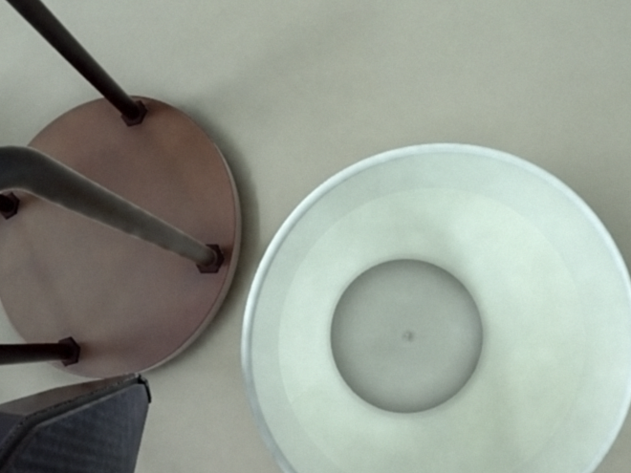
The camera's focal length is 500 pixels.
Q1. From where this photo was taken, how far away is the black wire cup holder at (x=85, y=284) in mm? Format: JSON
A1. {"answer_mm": 165}

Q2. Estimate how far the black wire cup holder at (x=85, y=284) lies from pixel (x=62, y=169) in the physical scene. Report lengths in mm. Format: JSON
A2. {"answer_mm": 106}

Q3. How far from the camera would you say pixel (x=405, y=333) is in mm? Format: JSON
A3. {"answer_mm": 156}

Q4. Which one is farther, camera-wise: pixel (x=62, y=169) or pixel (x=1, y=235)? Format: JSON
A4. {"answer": "pixel (x=1, y=235)"}

